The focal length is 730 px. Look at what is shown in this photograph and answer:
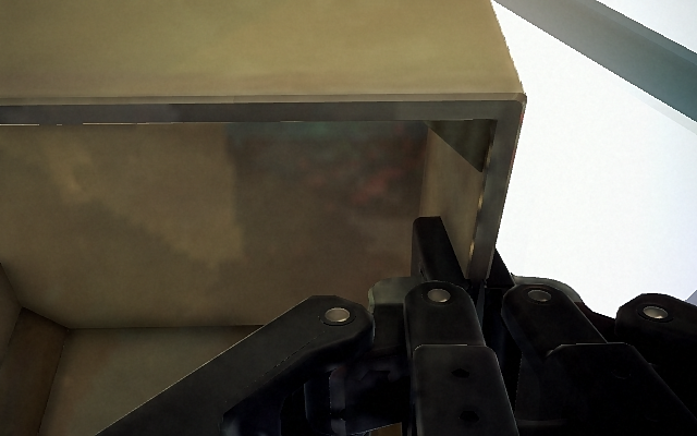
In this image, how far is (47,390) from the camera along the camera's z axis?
8.55 inches

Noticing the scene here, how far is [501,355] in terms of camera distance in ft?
0.43

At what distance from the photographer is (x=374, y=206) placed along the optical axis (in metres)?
0.20

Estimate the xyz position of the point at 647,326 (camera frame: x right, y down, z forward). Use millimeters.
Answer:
(49, 18, 119)

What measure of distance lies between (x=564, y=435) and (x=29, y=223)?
0.16 m

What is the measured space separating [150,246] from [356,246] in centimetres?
6.0

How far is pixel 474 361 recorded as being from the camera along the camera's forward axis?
10.0 centimetres

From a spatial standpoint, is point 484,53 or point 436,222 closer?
point 484,53

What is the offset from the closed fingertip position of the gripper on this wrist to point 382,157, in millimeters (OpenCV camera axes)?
(-14, -24, 16)

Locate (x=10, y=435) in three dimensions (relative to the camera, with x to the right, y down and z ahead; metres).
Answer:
(-0.094, 0.060, 0.201)

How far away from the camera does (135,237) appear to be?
0.21 metres

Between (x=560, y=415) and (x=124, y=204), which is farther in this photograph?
(x=124, y=204)

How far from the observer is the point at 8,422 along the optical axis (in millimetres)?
203

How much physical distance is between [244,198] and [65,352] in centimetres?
8.3

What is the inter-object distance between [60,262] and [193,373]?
125 millimetres

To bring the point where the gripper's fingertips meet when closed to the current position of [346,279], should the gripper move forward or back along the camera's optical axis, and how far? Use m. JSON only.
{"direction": "forward", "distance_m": 0.050}

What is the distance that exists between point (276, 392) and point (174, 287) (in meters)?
0.12

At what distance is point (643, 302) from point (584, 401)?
0.122 feet

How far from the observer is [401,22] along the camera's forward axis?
0.409 feet

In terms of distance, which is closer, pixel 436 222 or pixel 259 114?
pixel 259 114

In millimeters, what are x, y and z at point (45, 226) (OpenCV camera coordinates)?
(-85, 2, 203)

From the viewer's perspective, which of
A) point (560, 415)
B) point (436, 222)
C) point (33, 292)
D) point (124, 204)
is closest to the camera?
point (560, 415)

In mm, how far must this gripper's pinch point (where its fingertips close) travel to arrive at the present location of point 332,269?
54

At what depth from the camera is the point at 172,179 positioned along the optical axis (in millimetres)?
192

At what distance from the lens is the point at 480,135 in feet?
0.38

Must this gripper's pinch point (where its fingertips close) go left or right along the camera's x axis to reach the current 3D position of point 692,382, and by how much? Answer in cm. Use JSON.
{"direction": "right", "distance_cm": 3.8}

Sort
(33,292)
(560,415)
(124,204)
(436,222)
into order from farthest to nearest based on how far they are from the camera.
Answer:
(33,292) → (124,204) → (436,222) → (560,415)
